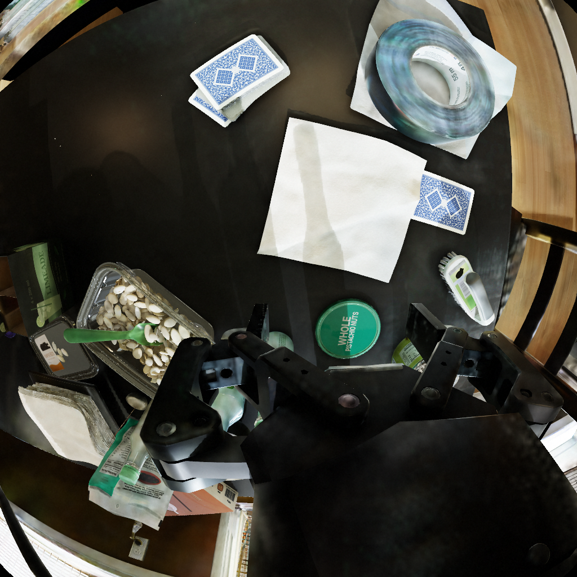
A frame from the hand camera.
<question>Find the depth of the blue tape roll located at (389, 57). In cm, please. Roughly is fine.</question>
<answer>20</answer>
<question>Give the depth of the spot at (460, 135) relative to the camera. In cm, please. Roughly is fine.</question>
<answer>22</answer>
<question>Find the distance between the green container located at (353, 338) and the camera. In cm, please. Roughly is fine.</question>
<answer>35</answer>
